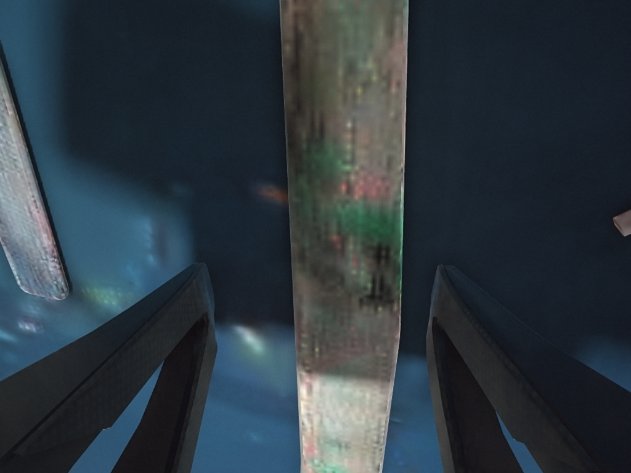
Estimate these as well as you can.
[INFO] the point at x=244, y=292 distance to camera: 4.9 inches.
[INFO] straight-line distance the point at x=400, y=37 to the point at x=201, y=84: 1.9 inches.
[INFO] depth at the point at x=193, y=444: 3.5 inches.
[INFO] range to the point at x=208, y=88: 4.0 inches.
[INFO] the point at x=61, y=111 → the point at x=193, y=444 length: 3.6 inches.
